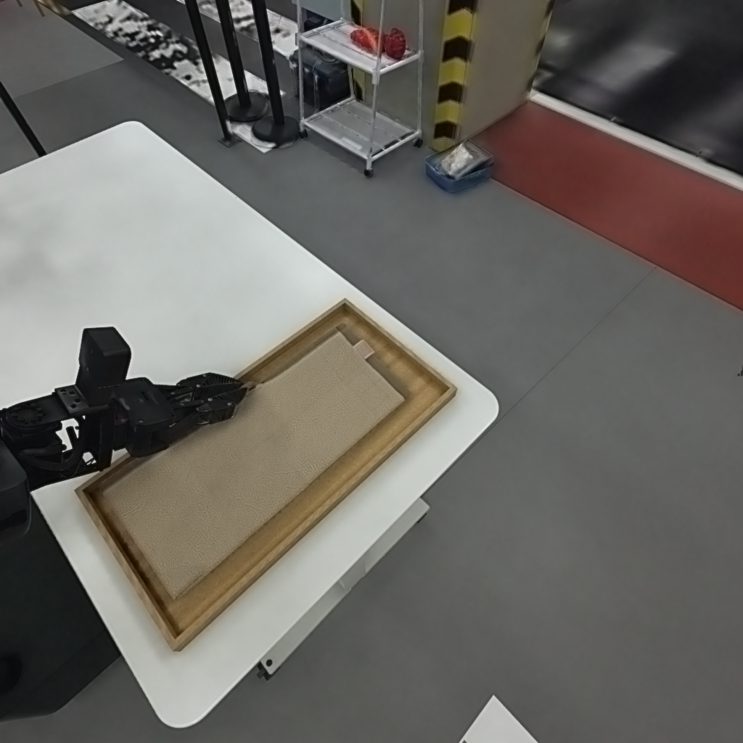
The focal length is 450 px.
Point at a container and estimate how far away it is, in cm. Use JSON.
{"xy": [458, 175], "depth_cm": 227.1}
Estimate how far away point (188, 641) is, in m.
0.54
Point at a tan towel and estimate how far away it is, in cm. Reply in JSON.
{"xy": [157, 503], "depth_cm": 57.6}
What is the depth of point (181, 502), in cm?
58.3
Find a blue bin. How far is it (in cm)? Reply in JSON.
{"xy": [436, 175], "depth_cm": 228.3}
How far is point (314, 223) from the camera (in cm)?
217.1
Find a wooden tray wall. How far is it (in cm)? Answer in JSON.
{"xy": [202, 620], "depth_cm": 53.3}
